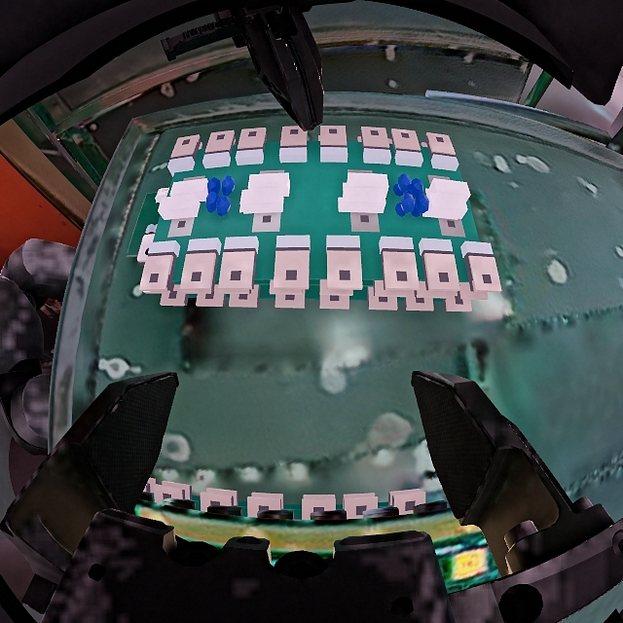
Relative to my fingertips, how far to the side is the spot at pixel (38, 353)?

359 millimetres to the left

What would it take, sideways and vertically, for the arm to point at the spot at pixel (263, 189)?

17 millimetres to the left, then 67 millimetres up

Camera frame question: should the TCP go up or down to point at the spot at pixel (316, 225)?

up

Sideways adjustment for the spot at pixel (316, 225)?

8 millimetres to the right

The spot at pixel (263, 189) — depth?

139 millimetres

